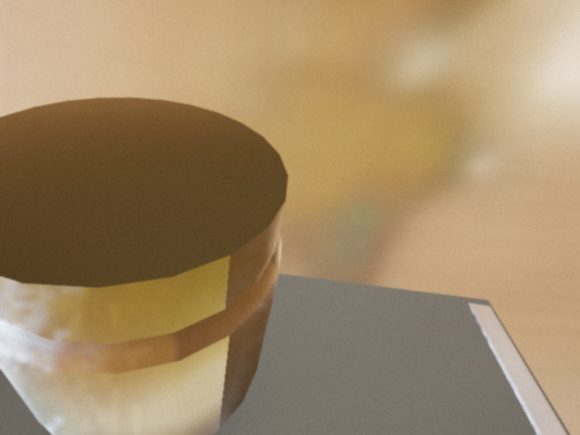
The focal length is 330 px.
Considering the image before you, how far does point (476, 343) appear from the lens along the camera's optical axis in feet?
0.496

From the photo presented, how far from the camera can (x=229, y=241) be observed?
0.059 m

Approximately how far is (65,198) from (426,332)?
0.151 m

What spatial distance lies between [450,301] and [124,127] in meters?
0.168

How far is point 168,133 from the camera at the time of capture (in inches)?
3.64

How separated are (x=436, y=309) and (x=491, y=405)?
0.152 ft

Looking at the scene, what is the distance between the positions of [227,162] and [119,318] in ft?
0.143

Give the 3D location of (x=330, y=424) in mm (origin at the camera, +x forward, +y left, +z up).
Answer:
(115, -14, -73)

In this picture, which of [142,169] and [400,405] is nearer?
[142,169]

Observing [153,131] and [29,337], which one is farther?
[153,131]

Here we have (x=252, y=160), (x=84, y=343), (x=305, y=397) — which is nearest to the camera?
(x=84, y=343)

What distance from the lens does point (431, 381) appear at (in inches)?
5.22

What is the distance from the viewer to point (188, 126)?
9.9 centimetres

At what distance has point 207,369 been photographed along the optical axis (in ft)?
0.235

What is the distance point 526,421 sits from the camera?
124mm

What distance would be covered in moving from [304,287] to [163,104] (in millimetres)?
104

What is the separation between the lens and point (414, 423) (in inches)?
4.67

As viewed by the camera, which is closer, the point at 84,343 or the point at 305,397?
the point at 84,343

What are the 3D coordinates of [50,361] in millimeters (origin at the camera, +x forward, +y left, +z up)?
(60, 44, -27)

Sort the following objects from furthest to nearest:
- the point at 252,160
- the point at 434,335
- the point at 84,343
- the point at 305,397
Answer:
the point at 434,335
the point at 305,397
the point at 252,160
the point at 84,343

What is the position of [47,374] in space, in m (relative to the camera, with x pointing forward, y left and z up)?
(0.062, 0.046, -0.030)

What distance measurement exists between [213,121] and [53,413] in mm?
88

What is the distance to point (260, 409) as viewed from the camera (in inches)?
4.56
